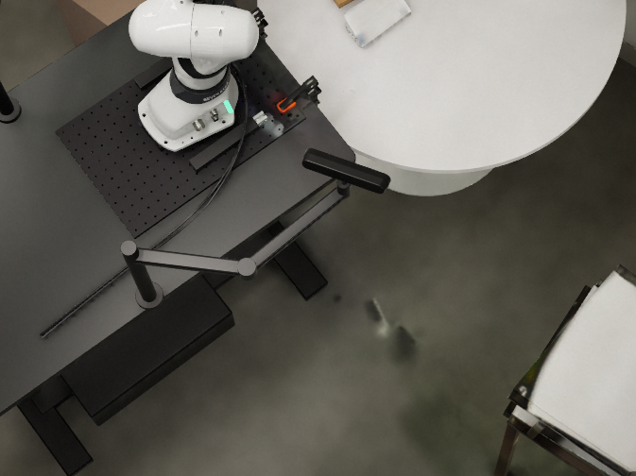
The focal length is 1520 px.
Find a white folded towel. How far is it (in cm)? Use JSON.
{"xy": [371, 15], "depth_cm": 369.5}
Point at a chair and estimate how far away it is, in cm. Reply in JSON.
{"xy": [634, 335], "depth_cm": 365.7}
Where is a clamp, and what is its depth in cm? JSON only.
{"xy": [307, 84], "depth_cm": 335.3}
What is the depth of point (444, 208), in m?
4.367
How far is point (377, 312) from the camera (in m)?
4.268
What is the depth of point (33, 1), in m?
4.561
